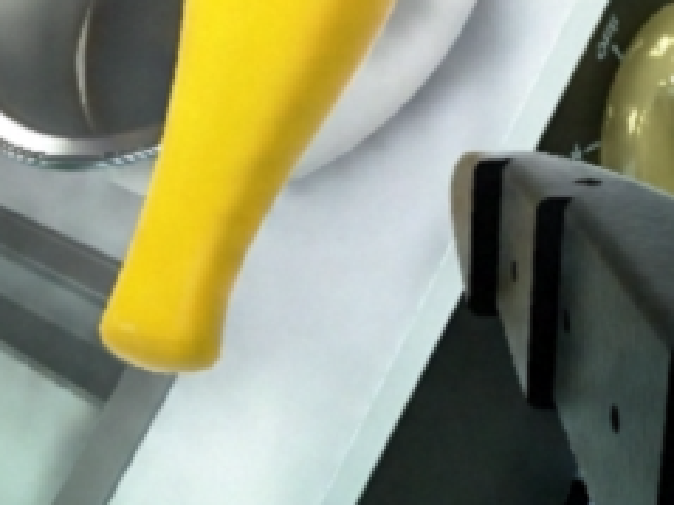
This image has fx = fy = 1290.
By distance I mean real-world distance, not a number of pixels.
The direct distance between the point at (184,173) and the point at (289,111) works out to 0.5 inches.
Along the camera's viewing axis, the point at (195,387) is 7.5 inches out.
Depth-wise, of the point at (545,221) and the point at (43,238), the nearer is the point at (545,221).
